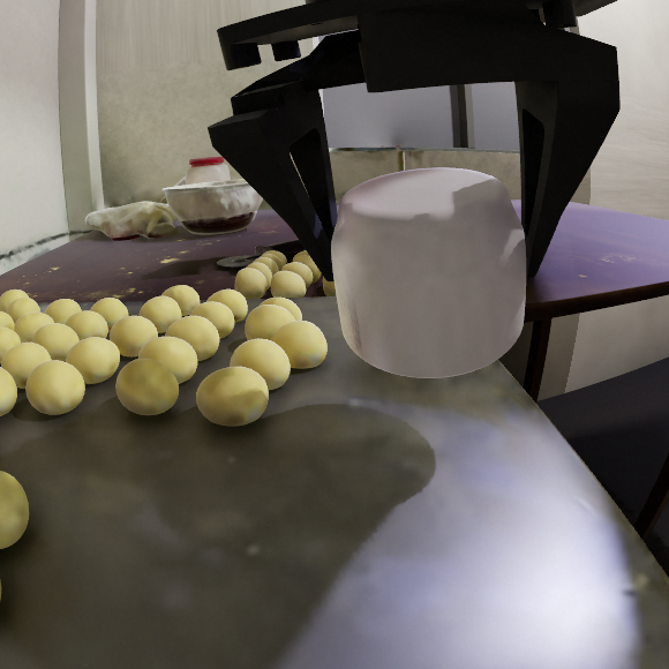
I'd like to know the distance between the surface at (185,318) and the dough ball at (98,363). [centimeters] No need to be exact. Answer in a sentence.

In the real scene, the surface at (185,318) and the dough ball at (98,363) are separated by 6 cm, point to point.

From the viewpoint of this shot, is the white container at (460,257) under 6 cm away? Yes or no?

No.

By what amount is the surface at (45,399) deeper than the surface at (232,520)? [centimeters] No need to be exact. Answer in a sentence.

Relative to the surface at (232,520), the surface at (45,399) is further back by 4 cm.

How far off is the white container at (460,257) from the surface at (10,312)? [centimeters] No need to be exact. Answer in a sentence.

The direct distance between the surface at (10,312) and the white container at (460,257) works out to 35 cm.

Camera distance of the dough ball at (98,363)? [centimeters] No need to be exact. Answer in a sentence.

The range from the camera to the dough ball at (98,363) is 22 cm.

